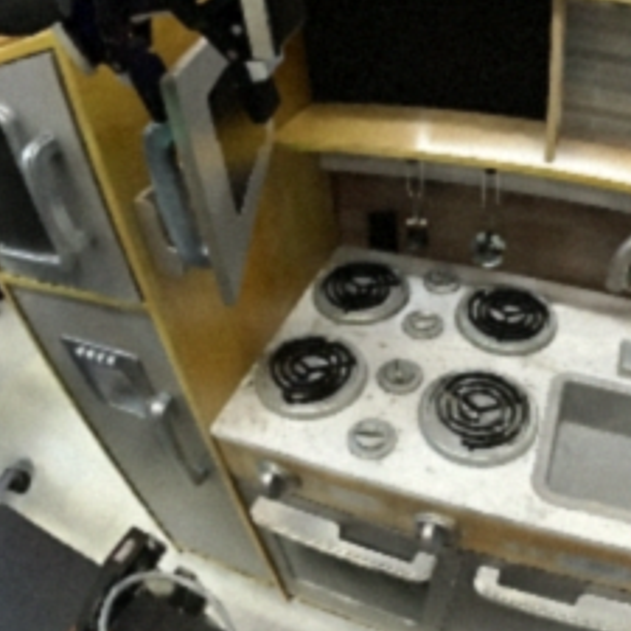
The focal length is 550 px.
Operator: Depth to the oven door located at (x=354, y=579), please. In m, please. Digits only.
Robot: 0.766
Operator: The toy kitchen door located at (x=26, y=225) is how far from the camera? In m, please. Digits only.
Robot: 0.493
Operator: how far away is the surface at (x=545, y=43) from the camera in this shot
In m, please. Digits only.
Robot: 0.511
Operator: Distance from the oven door located at (x=354, y=579) to the toy kitchen door located at (x=26, y=225)? In m, please. Digits only.
Robot: 0.666
Operator: What distance separates the surface at (x=1, y=410) from the surface at (x=105, y=503)? In m, please. Digits only.
Robot: 0.577
Operator: Report the point-to-point distance between the surface at (x=545, y=43) and the surface at (x=531, y=270). In m, please. Digits only.
Robot: 0.327
